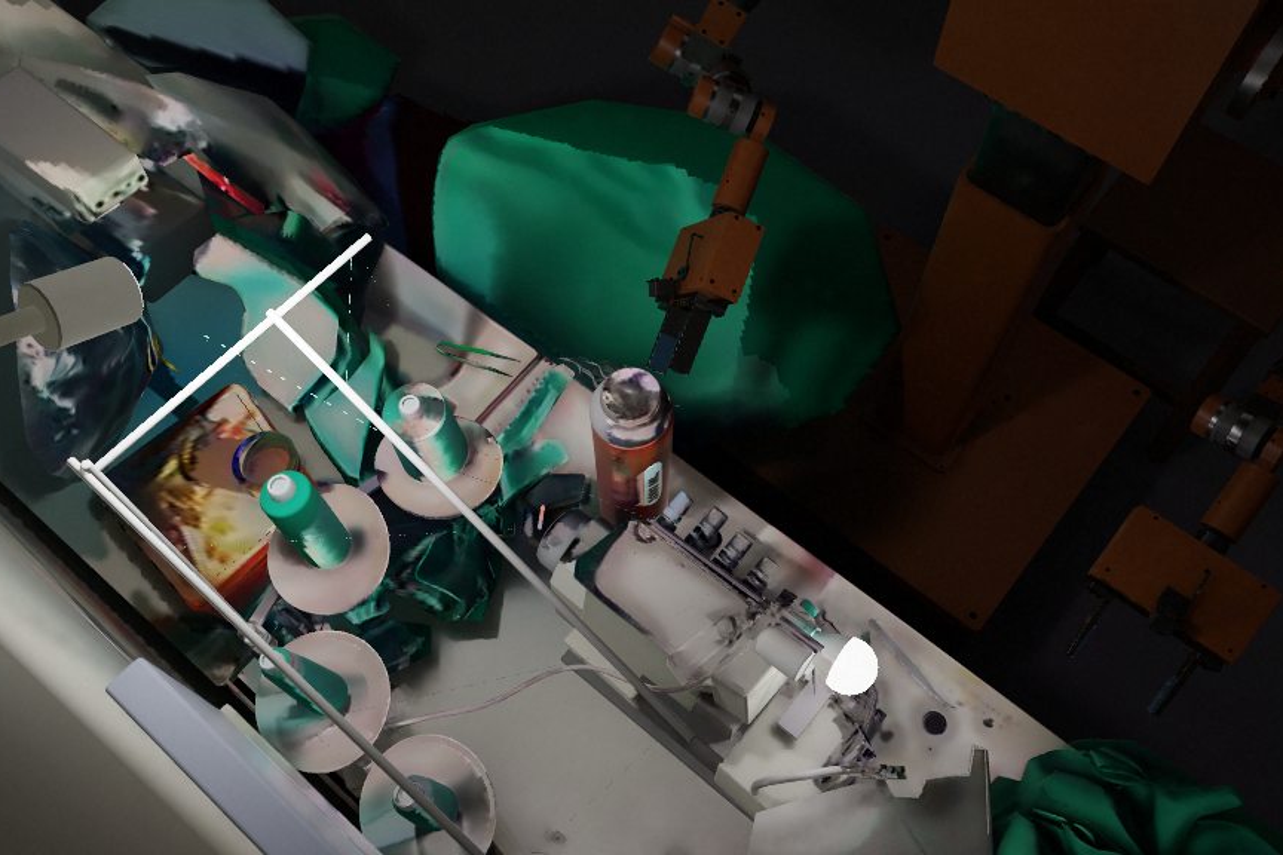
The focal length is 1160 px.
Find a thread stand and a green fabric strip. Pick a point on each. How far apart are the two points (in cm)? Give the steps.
Thread stand: at (474, 821), depth ≈ 102.3 cm
Green fabric strip: at (533, 456), depth ≈ 143.3 cm
Difference across the image ≈ 31.3 cm
Depth difference = 143.3 - 102.3 = 41.0 cm
Total distance = √(difference across the image² + depth difference²) = √(31.3² + 41.0²) = 51.6 cm
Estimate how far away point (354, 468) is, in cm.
134.6
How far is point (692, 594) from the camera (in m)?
1.126
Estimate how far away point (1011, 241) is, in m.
1.435
